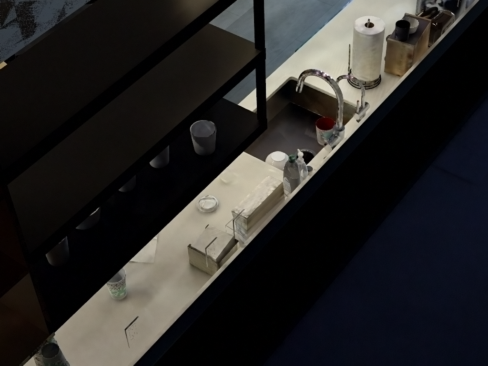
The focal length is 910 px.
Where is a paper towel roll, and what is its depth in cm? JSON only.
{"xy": [365, 50], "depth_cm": 422.7}
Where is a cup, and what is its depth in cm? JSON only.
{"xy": [206, 141], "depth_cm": 310.4}
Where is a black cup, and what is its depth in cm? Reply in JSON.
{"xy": [400, 32], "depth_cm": 427.4}
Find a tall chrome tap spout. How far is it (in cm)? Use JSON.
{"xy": [333, 82], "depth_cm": 387.2}
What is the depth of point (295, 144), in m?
4.387
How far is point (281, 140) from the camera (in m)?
4.406
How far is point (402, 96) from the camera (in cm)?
435.3
